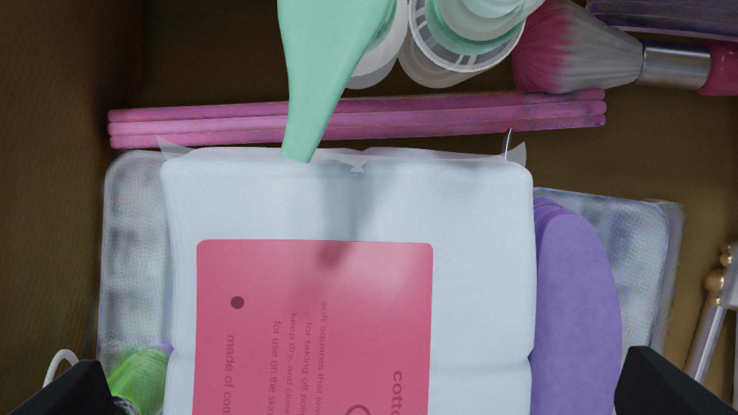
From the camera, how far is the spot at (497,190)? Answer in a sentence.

The distance between the lens and the spot at (497,190) is 6.2 inches.

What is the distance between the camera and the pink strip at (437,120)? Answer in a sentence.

The pink strip at (437,120) has a depth from the camera of 7.9 inches.

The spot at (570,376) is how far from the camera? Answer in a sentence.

Along the camera's viewing axis, the spot at (570,376) is 7.1 inches out.

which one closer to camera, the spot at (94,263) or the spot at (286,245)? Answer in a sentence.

Of the spot at (94,263) and the spot at (286,245), the lower depth value goes to the spot at (286,245).

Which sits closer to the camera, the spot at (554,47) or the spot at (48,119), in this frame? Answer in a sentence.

Between the spot at (554,47) and the spot at (48,119), the one more in the foreground is the spot at (48,119).

